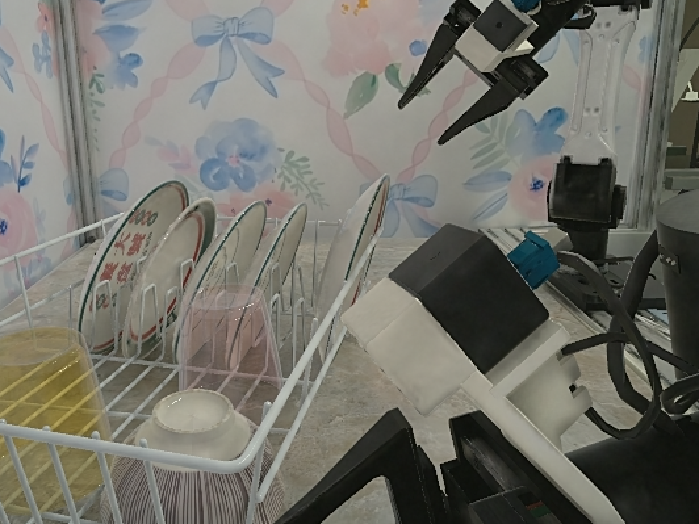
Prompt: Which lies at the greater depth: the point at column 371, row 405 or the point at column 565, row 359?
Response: It would be the point at column 371, row 405.

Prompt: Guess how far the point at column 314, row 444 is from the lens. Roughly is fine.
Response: 47 centimeters.

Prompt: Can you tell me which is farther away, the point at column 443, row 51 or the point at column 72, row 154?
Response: the point at column 72, row 154

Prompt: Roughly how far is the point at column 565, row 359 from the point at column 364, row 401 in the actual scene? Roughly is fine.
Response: Around 37 centimeters.

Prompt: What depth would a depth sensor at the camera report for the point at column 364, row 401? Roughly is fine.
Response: The point at column 364, row 401 sits about 54 centimeters away.

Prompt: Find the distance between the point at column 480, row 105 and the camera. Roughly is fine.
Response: Approximately 52 centimeters.

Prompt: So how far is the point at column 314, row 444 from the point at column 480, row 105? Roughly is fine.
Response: Around 32 centimeters.

